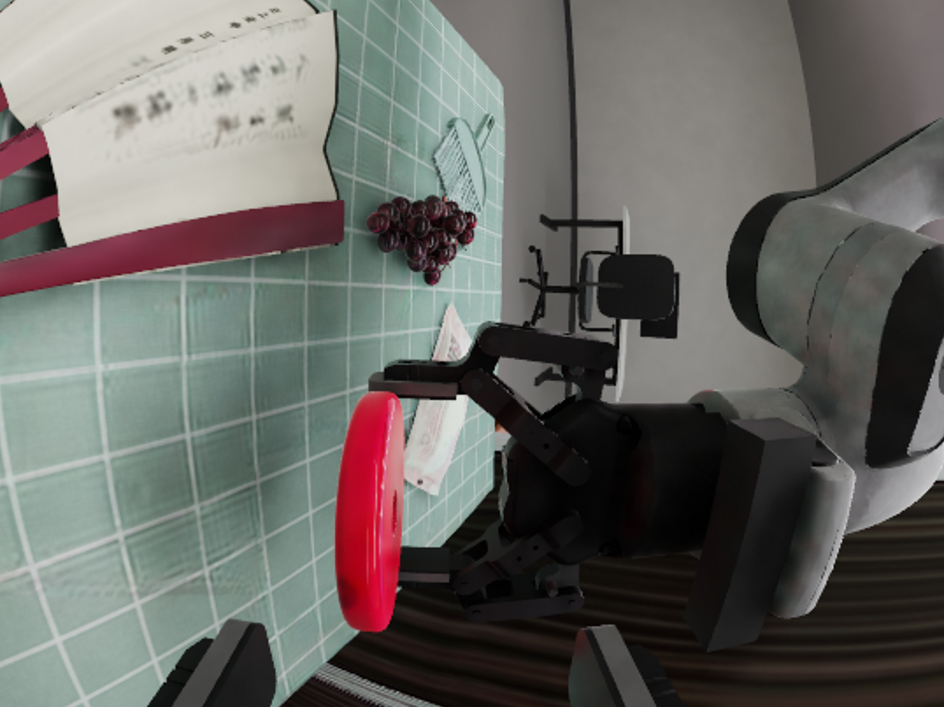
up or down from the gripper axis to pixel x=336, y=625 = down
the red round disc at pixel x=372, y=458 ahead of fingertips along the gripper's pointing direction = 3 in
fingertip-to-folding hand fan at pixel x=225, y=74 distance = 9 in
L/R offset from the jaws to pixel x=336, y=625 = 3 in to the left
